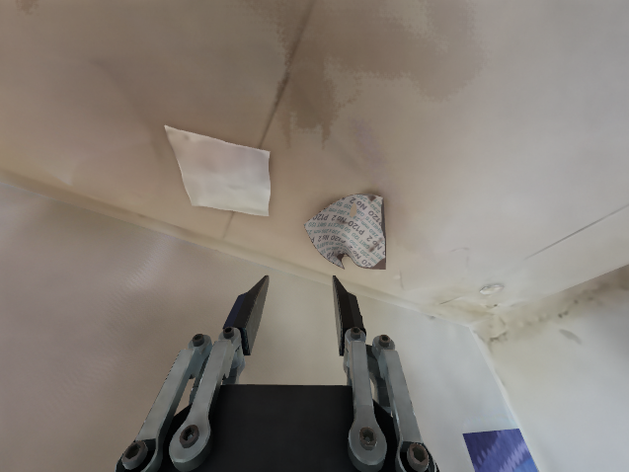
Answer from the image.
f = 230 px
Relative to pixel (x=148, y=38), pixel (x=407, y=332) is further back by 10 inches.
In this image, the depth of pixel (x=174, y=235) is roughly 12 inches.
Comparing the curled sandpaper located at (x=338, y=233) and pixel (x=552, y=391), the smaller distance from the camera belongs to the curled sandpaper located at (x=338, y=233).
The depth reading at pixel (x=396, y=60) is 7 inches.
